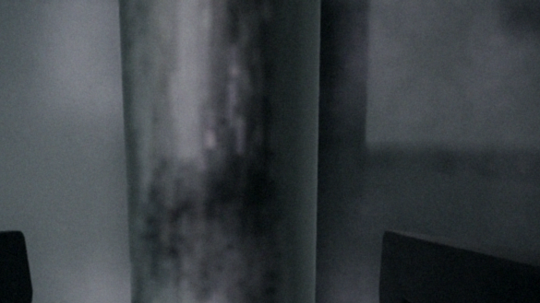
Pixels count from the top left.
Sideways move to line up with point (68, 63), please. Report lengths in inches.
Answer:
Left 1.5 in
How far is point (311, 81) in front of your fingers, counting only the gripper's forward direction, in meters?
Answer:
0.012 m
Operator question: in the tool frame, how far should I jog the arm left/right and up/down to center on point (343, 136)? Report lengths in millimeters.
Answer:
Right 30 mm, then up 15 mm
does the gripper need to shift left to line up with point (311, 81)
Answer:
No
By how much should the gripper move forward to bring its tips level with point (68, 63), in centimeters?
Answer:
4.8 cm
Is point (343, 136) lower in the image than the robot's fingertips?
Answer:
No
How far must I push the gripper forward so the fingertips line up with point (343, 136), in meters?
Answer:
0.036 m
